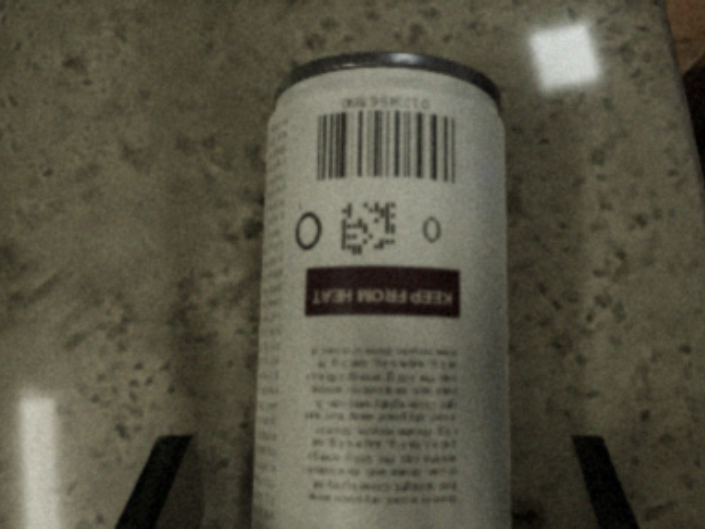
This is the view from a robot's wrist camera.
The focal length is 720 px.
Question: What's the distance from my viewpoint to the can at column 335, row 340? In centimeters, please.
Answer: around 13.3 centimeters

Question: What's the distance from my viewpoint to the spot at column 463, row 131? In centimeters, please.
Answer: around 14.2 centimeters

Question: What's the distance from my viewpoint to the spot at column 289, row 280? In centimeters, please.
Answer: around 14.1 centimeters

